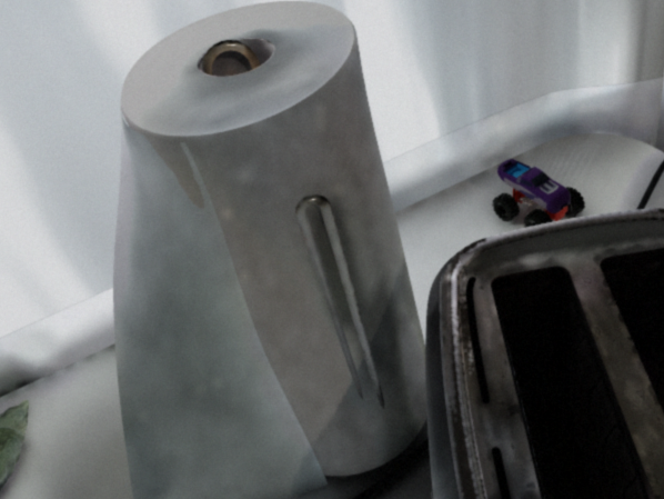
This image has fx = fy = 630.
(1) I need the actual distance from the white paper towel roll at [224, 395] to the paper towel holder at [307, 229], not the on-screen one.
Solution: 13.9 cm
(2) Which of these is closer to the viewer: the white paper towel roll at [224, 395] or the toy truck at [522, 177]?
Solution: The white paper towel roll
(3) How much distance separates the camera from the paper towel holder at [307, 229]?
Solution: 28.2 cm
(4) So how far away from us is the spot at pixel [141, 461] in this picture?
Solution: 41.1 cm
